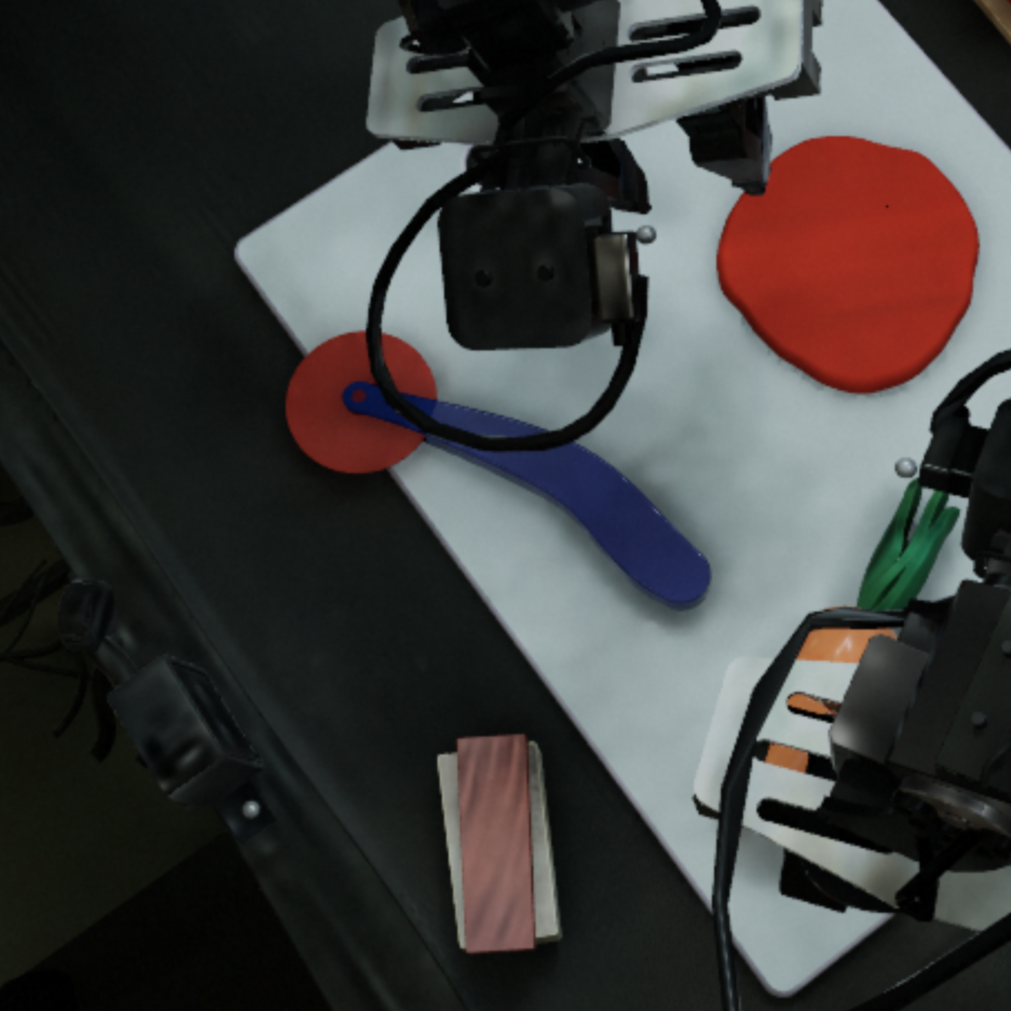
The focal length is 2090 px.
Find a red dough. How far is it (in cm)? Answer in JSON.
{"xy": [882, 284], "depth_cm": 80.8}
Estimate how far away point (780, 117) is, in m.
0.844
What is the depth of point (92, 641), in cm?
76.3
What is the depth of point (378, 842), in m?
0.765
